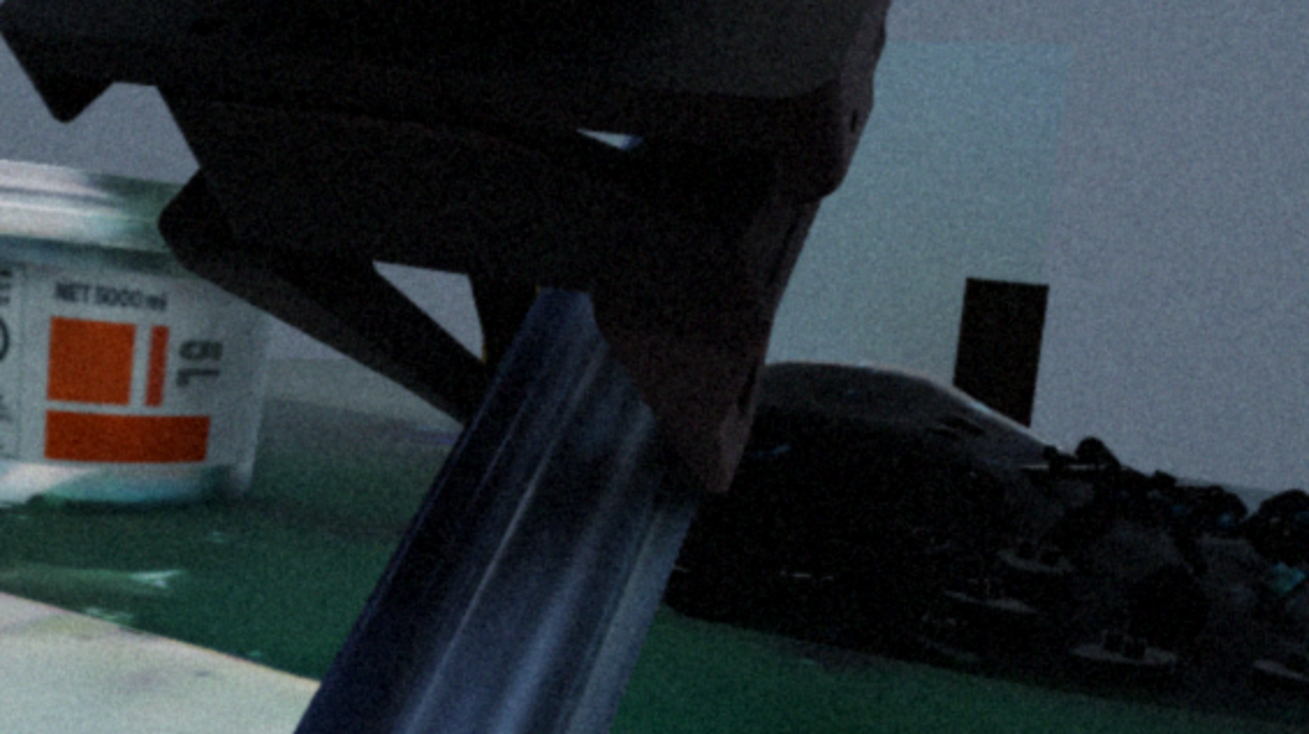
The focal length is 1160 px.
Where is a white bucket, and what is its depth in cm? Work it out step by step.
Location: (26, 258)
Edge pixels: (62, 508), (104, 174)
Size in pixels = √((104 − 62)² + (508 − 174)²) = 337 px
Physical size ≈ 20.1 cm
Depth = focal length × physical size ÷ size in pixels = 1160 × 20.1 ÷ 337 = 69.2 cm
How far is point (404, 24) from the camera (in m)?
0.119
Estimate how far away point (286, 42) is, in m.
0.123
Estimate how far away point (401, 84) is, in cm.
11.9
